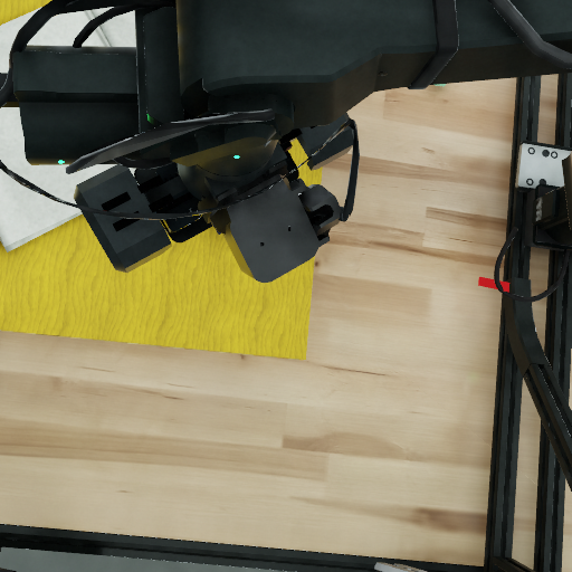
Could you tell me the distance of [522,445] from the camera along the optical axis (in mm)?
682

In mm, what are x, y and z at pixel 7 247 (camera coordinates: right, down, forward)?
(-226, -31, 528)

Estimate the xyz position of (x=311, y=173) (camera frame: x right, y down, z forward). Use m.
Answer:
(0.022, -0.099, 0.577)

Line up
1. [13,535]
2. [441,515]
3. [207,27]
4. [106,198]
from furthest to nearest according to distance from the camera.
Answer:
1. [441,515]
2. [13,535]
3. [106,198]
4. [207,27]

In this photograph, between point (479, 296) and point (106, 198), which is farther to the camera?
point (479, 296)

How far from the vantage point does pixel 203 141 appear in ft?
0.884

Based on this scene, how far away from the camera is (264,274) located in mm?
402

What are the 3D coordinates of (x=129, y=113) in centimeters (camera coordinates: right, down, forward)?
(-7.3, -8.0, 30.4)

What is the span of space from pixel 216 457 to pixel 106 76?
0.432 meters

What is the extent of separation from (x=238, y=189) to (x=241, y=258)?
0.043m

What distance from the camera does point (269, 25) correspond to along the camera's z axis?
244 millimetres

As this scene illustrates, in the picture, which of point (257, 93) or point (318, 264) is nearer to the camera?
point (257, 93)

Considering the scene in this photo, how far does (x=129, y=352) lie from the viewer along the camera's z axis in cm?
63.8

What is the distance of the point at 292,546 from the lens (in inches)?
24.99

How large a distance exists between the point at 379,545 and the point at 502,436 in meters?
0.165

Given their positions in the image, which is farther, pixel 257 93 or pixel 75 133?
pixel 75 133

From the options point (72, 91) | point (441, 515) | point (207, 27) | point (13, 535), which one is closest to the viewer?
point (207, 27)

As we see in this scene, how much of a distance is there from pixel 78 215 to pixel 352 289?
0.934 ft

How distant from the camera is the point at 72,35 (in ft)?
1.813

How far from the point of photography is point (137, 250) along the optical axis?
40.8 centimetres

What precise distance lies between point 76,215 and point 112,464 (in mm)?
243

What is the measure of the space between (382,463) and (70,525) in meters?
0.306

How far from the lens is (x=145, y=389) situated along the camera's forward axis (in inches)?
25.01
